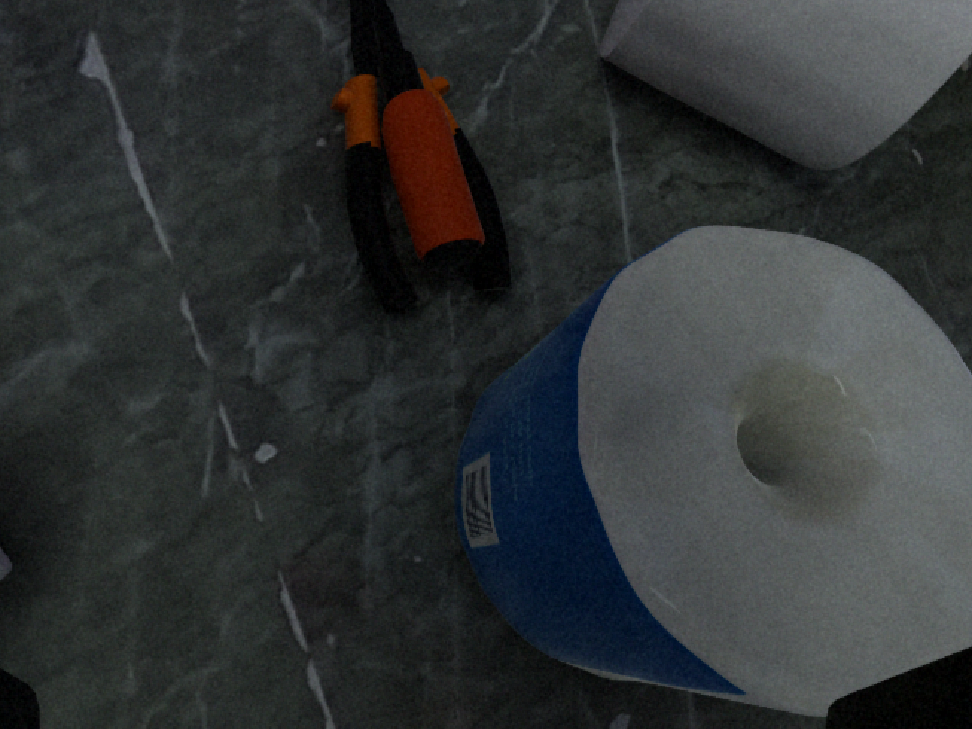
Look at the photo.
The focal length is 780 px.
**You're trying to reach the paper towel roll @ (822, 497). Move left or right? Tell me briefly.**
The answer is right.

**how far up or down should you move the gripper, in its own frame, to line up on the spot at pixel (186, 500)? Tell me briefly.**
The gripper should go 1.8 inches down.

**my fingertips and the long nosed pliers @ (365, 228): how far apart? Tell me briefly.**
The long nosed pliers @ (365, 228) are 8.5 inches away.

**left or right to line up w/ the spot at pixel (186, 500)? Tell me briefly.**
Left, as far as I can tell.

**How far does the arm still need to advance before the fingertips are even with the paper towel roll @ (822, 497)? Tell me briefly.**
Estimated 4.2 inches.

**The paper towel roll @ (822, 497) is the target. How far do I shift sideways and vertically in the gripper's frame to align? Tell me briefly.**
Move the gripper 3.8 inches right and 0.9 inches down.

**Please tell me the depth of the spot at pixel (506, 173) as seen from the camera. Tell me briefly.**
Close to 12.4 inches.

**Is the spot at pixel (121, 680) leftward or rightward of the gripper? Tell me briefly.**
The answer is left.

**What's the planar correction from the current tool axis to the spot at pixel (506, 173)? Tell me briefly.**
Move the gripper 1.7 inches right and 2.5 inches up.

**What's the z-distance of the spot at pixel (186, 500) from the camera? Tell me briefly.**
Roughly 9.7 inches.

